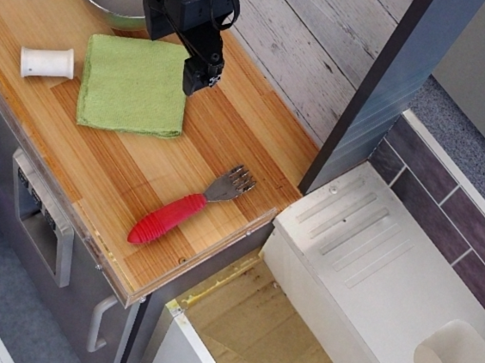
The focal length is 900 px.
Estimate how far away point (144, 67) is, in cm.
91.4
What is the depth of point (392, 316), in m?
0.837
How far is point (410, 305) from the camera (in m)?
0.846
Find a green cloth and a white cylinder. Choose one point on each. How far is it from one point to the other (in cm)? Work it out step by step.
Green cloth: at (137, 91), depth ≈ 89.9 cm
White cylinder: at (36, 63), depth ≈ 87.2 cm
Offset across the image ≈ 9.9 cm
Depth offset = 89.9 - 87.2 = 2.7 cm
Total distance = √(offset across the image² + depth offset²) = √(9.9² + 2.7²) = 10.3 cm
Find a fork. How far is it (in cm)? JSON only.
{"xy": [151, 226], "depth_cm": 82.6}
